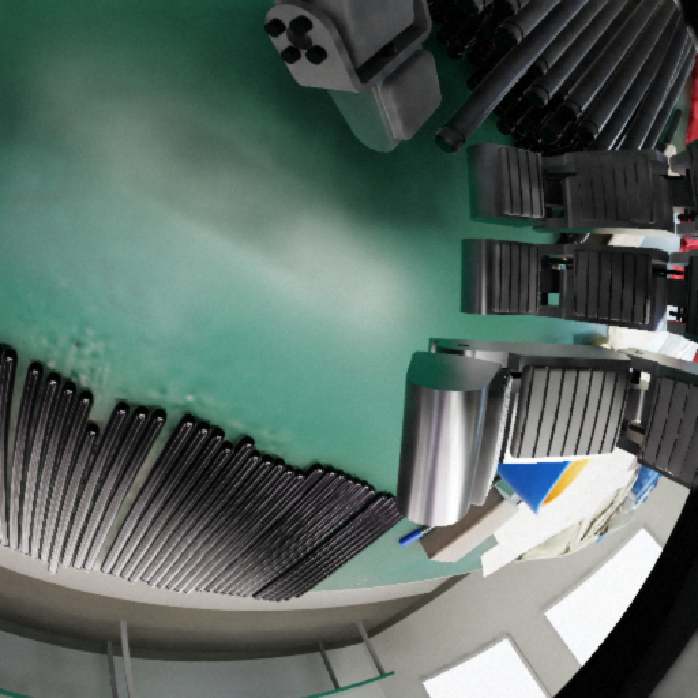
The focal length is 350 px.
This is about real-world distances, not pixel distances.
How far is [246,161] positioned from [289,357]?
8.4 cm

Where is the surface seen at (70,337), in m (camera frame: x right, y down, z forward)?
(-0.110, -0.005, 0.110)

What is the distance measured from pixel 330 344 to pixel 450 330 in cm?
6.7

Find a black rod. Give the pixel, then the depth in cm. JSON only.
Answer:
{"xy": [473, 112], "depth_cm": 7.9}

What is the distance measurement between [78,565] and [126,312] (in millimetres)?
200

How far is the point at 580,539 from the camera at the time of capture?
57.0 centimetres

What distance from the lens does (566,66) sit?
0.272 feet

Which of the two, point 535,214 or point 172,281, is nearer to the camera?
point 535,214

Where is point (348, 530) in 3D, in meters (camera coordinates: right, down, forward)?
(-0.001, 0.135, 0.240)

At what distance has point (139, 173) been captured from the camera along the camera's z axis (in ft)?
0.308

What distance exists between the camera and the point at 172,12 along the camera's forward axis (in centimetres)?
6.7

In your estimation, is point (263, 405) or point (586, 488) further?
point (586, 488)

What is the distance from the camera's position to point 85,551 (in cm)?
15.9

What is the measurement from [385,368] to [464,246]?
0.295ft

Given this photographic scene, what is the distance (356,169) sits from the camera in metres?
0.122

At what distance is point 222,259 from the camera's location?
121 mm

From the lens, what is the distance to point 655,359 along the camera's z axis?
0.064m

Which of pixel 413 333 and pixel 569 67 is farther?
pixel 413 333
